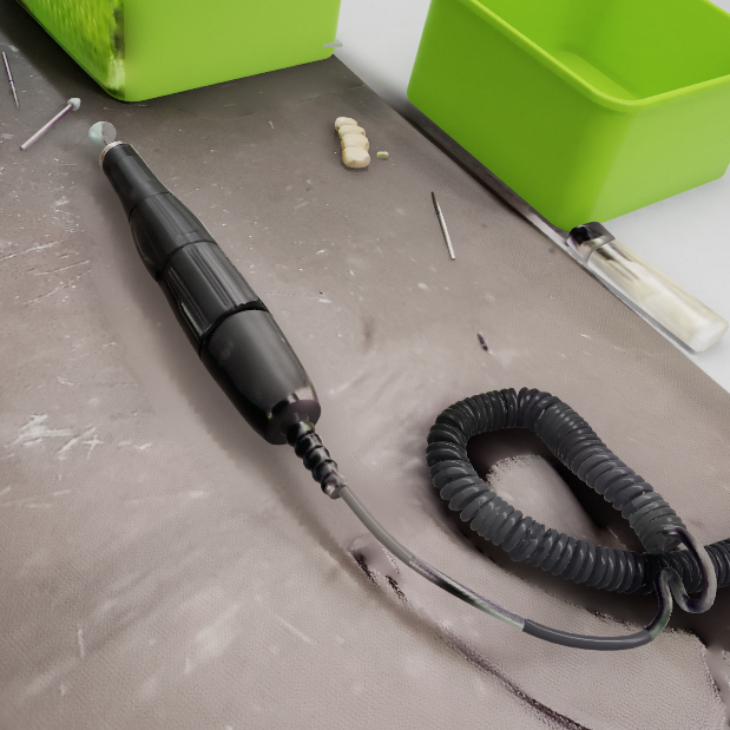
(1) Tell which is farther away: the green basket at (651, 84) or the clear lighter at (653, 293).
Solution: the green basket
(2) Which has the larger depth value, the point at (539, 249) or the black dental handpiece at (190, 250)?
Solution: the point at (539, 249)
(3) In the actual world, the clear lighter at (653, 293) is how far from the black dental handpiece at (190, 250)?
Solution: around 195 mm
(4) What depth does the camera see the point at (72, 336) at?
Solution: around 333 mm
